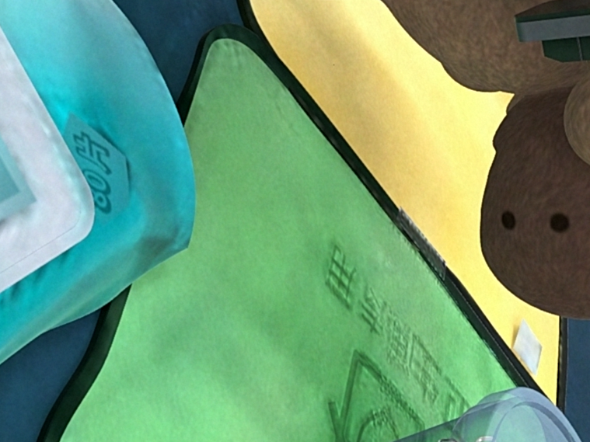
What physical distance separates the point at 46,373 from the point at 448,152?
30.8 centimetres

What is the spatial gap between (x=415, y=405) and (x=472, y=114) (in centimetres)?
19.9

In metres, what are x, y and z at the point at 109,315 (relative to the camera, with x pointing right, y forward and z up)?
(-0.051, 0.341, -0.026)

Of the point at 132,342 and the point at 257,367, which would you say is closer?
the point at 132,342

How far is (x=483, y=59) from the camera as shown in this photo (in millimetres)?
360

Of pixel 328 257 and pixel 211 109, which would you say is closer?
pixel 211 109

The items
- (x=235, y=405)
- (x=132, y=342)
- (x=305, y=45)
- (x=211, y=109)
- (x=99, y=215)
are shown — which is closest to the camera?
(x=99, y=215)

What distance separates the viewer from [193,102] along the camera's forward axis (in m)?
0.410

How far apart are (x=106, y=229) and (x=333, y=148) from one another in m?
0.194

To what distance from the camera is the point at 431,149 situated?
568 millimetres

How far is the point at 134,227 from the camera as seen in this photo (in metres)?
0.318

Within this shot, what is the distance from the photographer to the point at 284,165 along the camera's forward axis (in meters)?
0.449

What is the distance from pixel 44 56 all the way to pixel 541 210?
0.150 m

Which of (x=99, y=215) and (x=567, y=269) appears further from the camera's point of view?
(x=567, y=269)

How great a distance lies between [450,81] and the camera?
614mm

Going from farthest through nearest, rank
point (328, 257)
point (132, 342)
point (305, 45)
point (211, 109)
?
1. point (305, 45)
2. point (328, 257)
3. point (211, 109)
4. point (132, 342)

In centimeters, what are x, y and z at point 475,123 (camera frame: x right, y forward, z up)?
(9.3, 62.6, 5.1)

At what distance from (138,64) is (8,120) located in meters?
0.069

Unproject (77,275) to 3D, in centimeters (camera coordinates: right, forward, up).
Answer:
(-5.2, 29.2, -1.3)

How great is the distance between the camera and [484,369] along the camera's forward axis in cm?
54.6

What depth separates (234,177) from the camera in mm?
417

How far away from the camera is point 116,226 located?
12.14 inches

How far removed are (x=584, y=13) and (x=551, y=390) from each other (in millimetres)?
345
